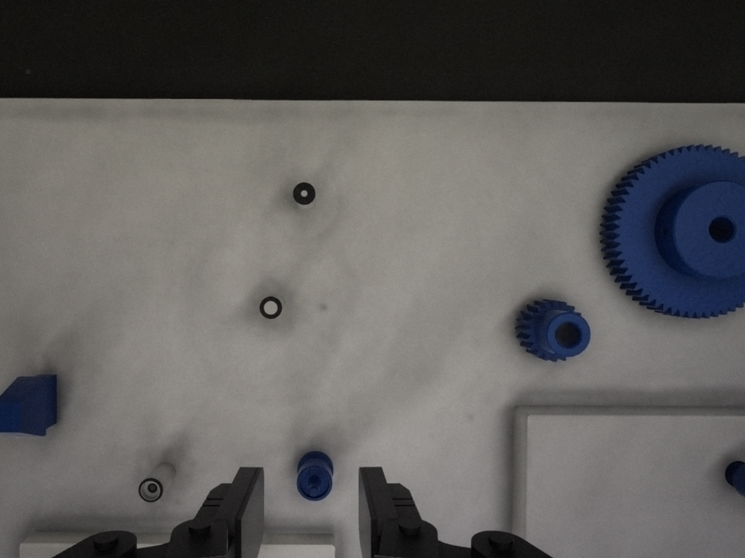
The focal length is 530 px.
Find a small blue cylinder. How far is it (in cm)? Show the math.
Pixel: (315, 471)
Opposite edges: (313, 501), (316, 451)
Apparent size = sqrt((316 - 313)**2 + (501 - 451)**2) = 50 px
Real size ~ 1.8 cm
Depth = focal length * real size / apparent size = 530 * 1.8 / 50 = 19.1 cm
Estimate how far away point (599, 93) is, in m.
0.202
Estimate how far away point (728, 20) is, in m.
0.201
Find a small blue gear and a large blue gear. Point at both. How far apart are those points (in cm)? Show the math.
Small blue gear: at (551, 328), depth ~ 17.6 cm
Large blue gear: at (693, 202), depth ~ 17.6 cm
Gap in the image plane ~ 6.3 cm
Depth gap = 17.6 - 17.6 = 0.0 cm
Straight-line distance = sqrt(gap in the image plane**2 + depth gap**2) = sqrt(6.3**2 + 0.0**2) = 6.3 cm
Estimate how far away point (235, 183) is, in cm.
19.6
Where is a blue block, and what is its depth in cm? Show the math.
Pixel: (24, 398)
Opposite edges: (24, 376), (24, 436)
Apparent size = 436 - 376 = 60 px
Real size ~ 2.0 cm
Depth = focal length * real size / apparent size = 530 * 2.0 / 60 = 17.7 cm
